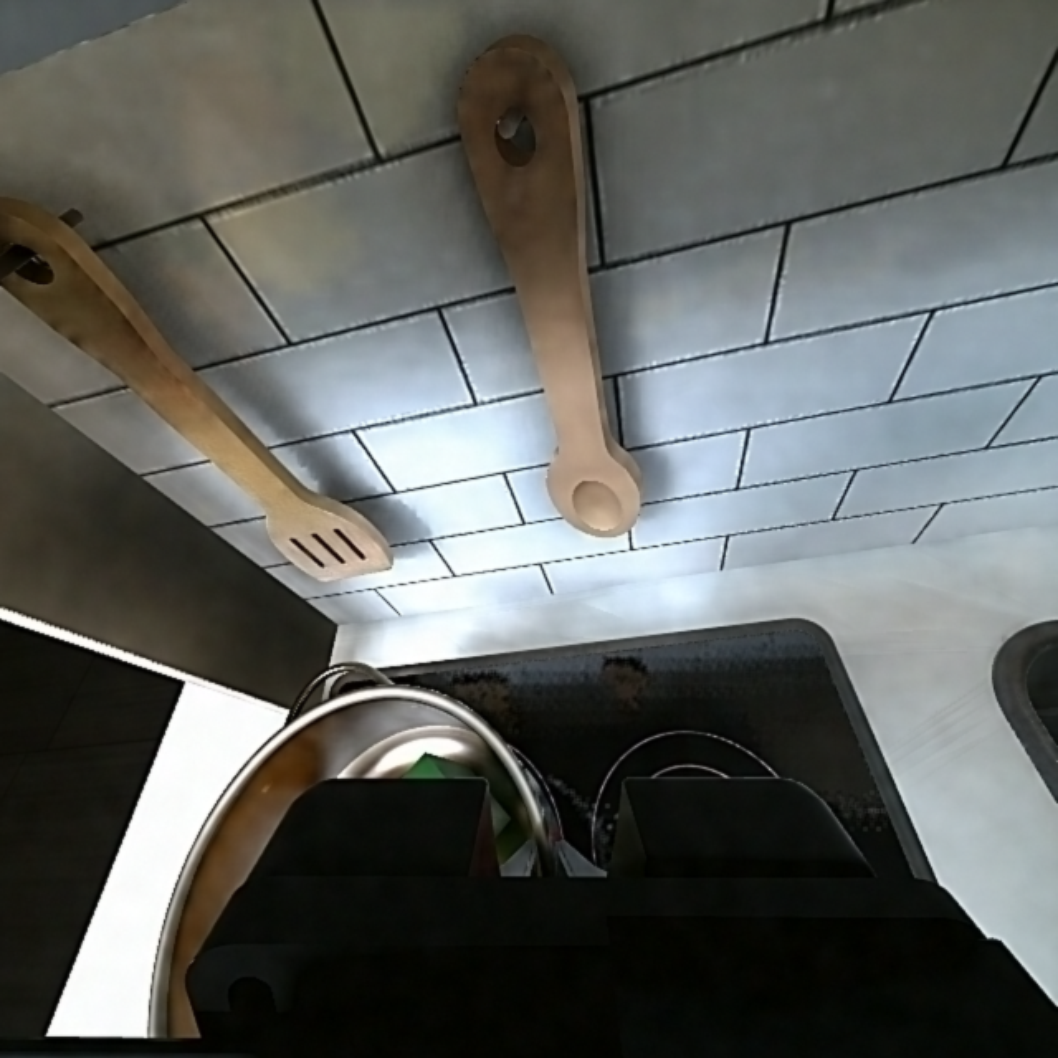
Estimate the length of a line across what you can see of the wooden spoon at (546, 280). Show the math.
Actual span ~ 14.6 cm
Opposite edges: (504, 36), (590, 535)
Apparent span = sqrt((590 - 504)**2 + (535 - 36)**2) = 506 px
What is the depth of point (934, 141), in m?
0.112
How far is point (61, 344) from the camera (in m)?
0.148
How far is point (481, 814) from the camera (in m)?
0.046
